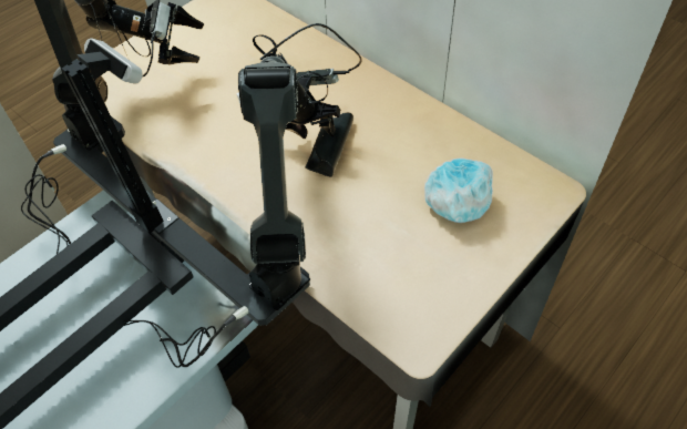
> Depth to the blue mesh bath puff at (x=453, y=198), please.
About 1.35 m
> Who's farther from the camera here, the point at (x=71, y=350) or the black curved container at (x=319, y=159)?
The black curved container at (x=319, y=159)
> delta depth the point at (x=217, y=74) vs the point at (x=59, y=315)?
About 0.29 m
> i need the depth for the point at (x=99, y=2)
About 1.45 m
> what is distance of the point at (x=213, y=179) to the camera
About 1.51 m
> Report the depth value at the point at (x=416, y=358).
About 1.24 m
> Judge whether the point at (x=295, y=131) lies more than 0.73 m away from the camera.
Yes
